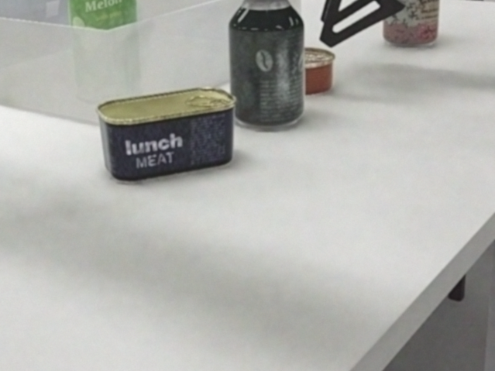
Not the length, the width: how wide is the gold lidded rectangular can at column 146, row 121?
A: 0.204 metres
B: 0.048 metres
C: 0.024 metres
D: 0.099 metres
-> D
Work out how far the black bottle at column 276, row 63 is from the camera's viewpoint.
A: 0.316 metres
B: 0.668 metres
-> B
